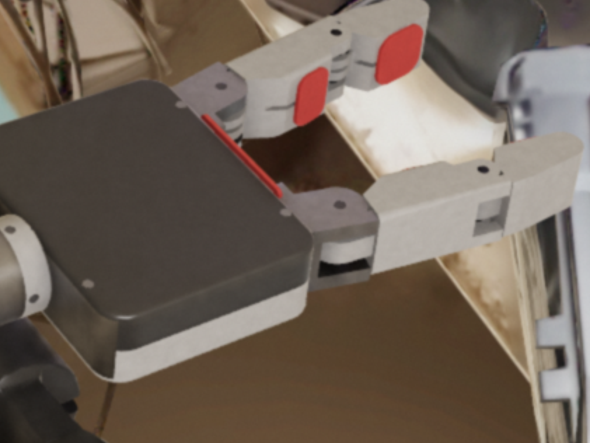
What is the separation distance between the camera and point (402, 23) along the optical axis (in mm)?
1339

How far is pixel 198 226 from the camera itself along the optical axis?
119.6 centimetres

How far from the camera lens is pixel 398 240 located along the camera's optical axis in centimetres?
123.4

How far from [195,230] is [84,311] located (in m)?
0.068

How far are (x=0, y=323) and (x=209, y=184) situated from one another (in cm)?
11.8

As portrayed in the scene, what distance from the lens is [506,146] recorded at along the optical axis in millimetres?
1270

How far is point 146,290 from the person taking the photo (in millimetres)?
1160

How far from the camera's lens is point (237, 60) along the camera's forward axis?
1.298 metres

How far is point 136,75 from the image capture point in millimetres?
2045

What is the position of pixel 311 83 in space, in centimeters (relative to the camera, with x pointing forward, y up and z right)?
(130.4, 6.8, 0.8)

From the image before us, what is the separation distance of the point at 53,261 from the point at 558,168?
25.5 centimetres

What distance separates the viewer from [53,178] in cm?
121.2

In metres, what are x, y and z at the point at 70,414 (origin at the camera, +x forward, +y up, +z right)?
(1.274, -0.093, -0.108)

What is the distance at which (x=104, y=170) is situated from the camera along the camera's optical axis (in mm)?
1220

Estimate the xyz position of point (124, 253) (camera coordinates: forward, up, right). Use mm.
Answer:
(1177, -14, -76)

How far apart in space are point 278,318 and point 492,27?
483 millimetres

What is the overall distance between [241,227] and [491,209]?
0.134 metres
